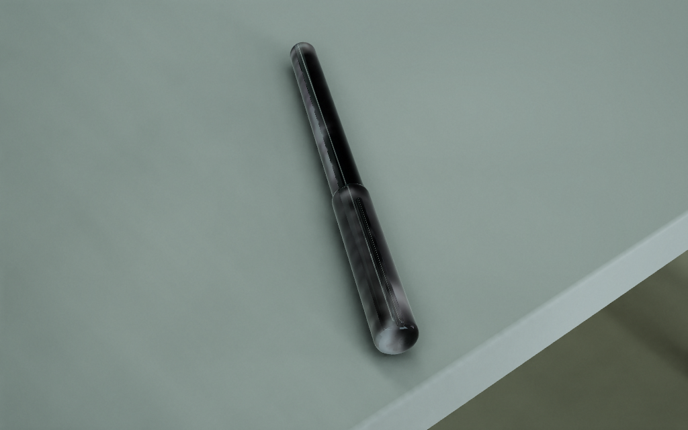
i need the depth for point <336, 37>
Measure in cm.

It's about 36.2 cm away.

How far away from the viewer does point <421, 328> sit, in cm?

It's about 23.6 cm away.

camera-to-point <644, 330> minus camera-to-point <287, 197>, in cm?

97.2 cm behind.

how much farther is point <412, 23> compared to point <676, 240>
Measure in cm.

Just about 8.6 cm.

